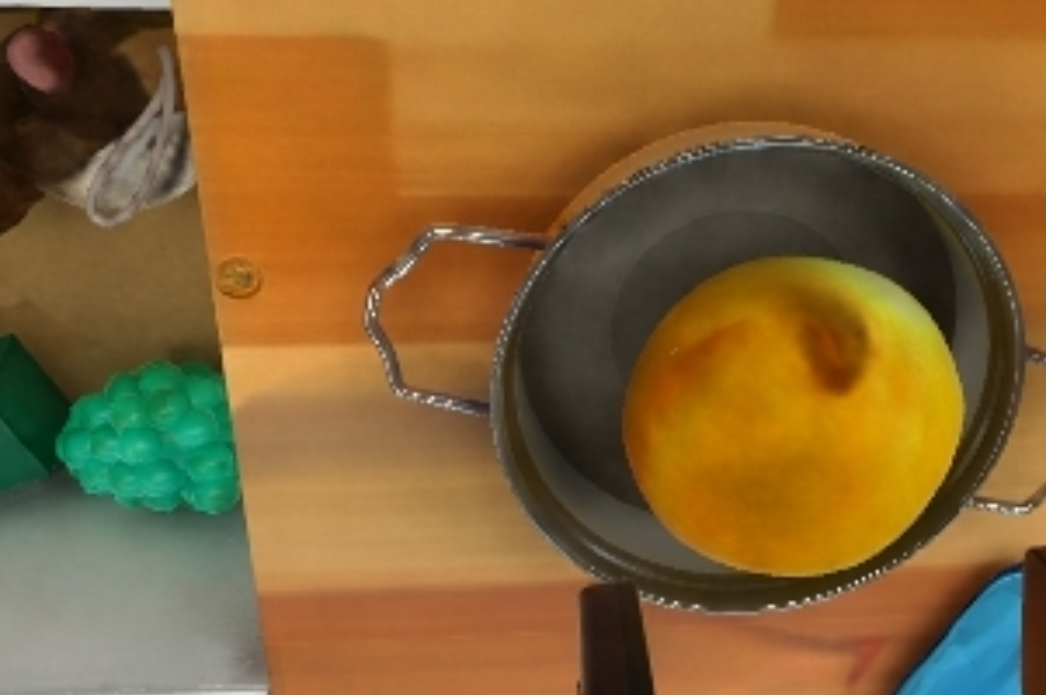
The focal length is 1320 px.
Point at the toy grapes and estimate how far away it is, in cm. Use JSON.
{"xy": [189, 429], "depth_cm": 34.1}
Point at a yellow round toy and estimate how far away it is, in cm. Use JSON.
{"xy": [787, 432], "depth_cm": 21.3}
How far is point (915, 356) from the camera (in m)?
0.224
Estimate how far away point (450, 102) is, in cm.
24.0
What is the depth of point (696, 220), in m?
0.255
